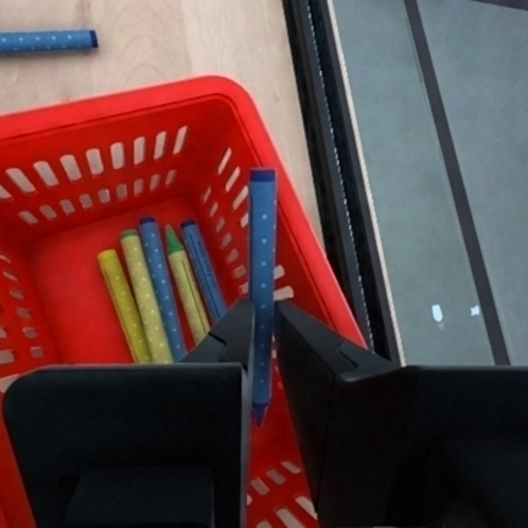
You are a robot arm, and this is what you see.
forward gap from the fingertips along the approach axis to the green crayon @ (182, 285) (inches): 1.4
the yellow-green crayon @ (158, 348) alignment move from the gripper axis (inches; use signs: + is right and down): (-1.5, 1.0)
L/R of the green crayon @ (182, 285) w.r.t. gripper: left
